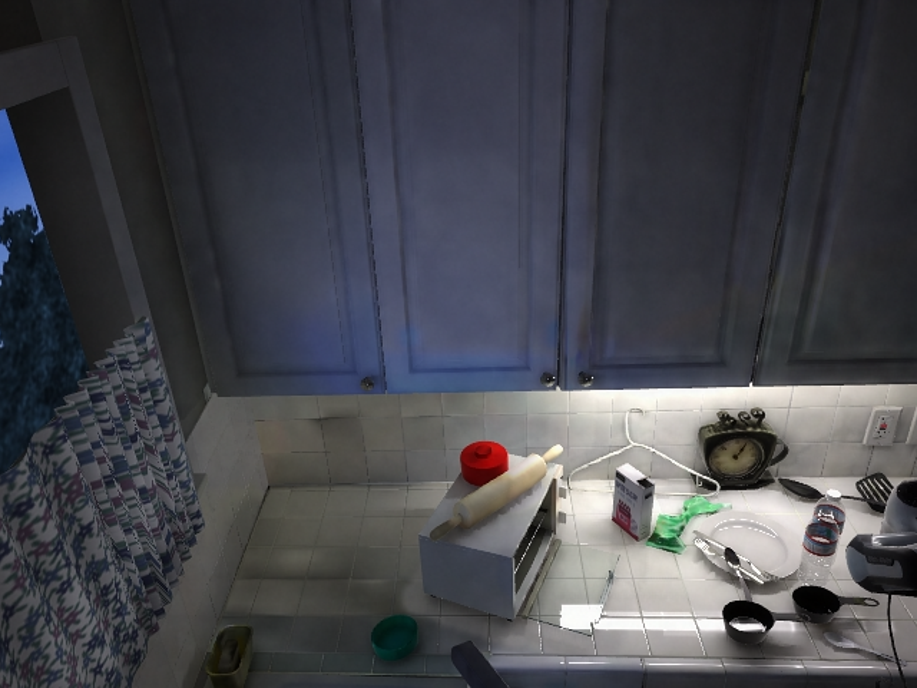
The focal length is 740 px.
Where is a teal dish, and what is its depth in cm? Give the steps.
Position in the image: (400, 641)
Endpoints: (371, 637), (418, 637)
Span in the image = 418 - 371 = 47 px
Physical span ≈ 10.5 cm
Distance = focal length × physical span / span in the image = 740 × 10.5 / 47 = 165.3 cm
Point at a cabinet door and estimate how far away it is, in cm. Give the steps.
Position in the image: (496, 204)
Endpoints: (368, 197), (563, 197)
Span in the image = 563 - 368 = 195 px
Physical span ≈ 36.8 cm
Distance = focal length × physical span / span in the image = 740 × 36.8 / 195 = 139.7 cm
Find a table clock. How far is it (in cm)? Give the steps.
Position in the image: (728, 463)
Endpoints: (700, 453), (787, 446)
Span in the image = √((787 - 700)² + (453 - 446)²) = 87 px
Physical span ≈ 23.0 cm
Distance = focal length × physical span / span in the image = 740 × 23.0 / 87 = 195.6 cm
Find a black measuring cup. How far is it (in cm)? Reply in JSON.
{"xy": [740, 617], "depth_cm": 160.4}
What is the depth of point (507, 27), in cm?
126.6
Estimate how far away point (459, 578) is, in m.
1.656
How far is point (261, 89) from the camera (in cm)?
135.3
